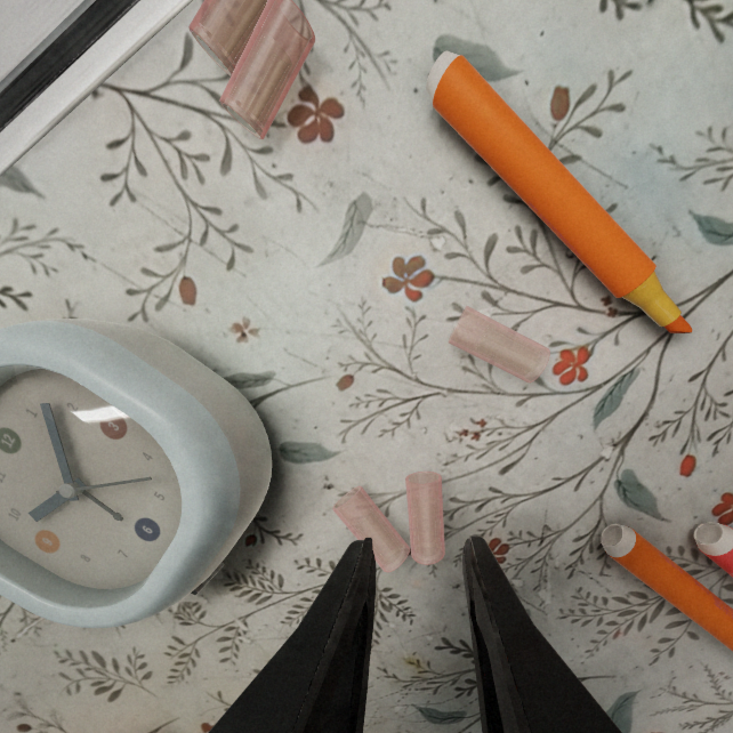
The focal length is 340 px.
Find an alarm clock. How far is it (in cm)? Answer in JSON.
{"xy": [51, 425], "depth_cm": 10.0}
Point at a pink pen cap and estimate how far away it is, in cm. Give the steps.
Pixel: (424, 529)
Edges: (422, 471), (428, 564)
Size in the image = √((428 - 422)² + (564 - 471)²) = 93 px
Real size ≈ 3.8 cm
Depth = focal length · real size / size in the image = 340 · 3.8 / 93 = 13.9 cm
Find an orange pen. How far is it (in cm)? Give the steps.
Pixel: (562, 201)
Edges: (433, 65), (680, 333)
Size in the image = √((680 - 433)² + (333 - 65)²) = 364 px
Real size ≈ 12.1 cm
Depth = focal length · real size / size in the image = 340 · 12.1 / 364 = 11.3 cm
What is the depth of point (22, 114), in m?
0.125
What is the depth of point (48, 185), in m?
0.129
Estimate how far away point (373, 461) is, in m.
0.148
